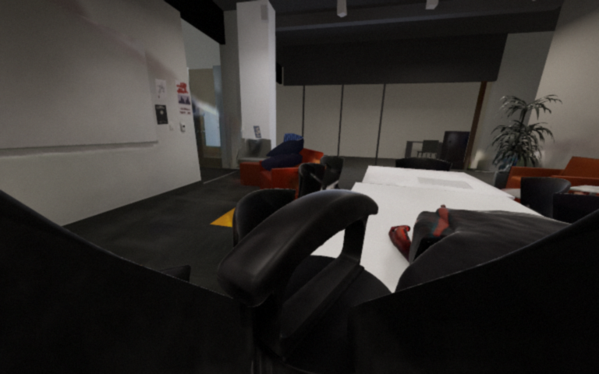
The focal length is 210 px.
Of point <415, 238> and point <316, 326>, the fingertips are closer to point <316, 326>.
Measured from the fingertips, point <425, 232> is four hundred twelve millimetres away.
